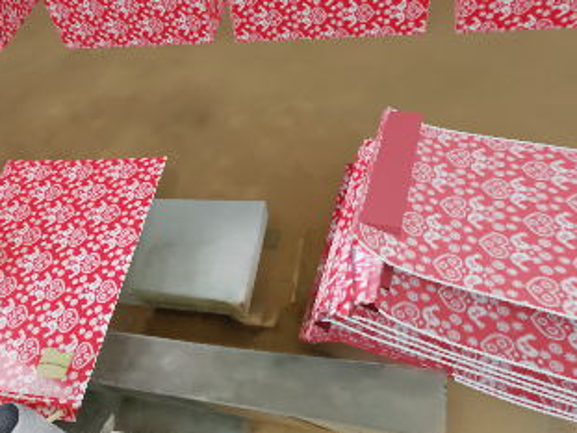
### Judge whether the red patterned sheet located at [492, 240] lies more than 80 cm away from the camera.
yep

### How much distance lies between the grey rectangular block located at [179, 251] and the spot at [188, 394], point to point?
37.9 cm

### I need to know which is nearer the camera, the grey rectangular block located at [179, 251] or the spot at [188, 380].
the spot at [188, 380]

### From where the camera sits, does the spot at [303, 331] lie nearer than the spot at [188, 394]?
nope

### Please report the distance between the lens and the spot at [264, 368].
102.6 cm

### What's the depth to the spot at [525, 160]?
122.0 cm

### Work out how far the red patterned board located at [52, 220] is from the red patterned sheet located at [492, 240].
110.7 cm

### Please tell me the depth of the red patterned board located at [52, 220] as seen from the camera.
134.7 cm

